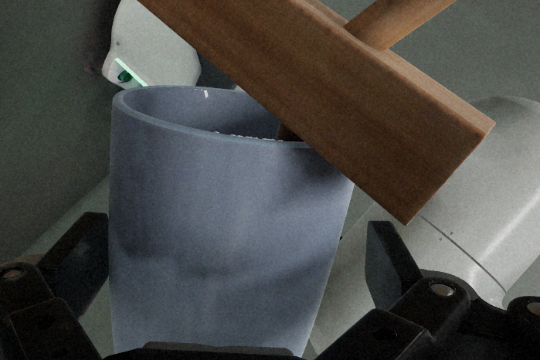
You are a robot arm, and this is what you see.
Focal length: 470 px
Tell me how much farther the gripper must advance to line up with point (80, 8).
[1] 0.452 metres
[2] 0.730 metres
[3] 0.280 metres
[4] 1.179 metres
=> 3
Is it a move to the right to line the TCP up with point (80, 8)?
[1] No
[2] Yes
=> 1
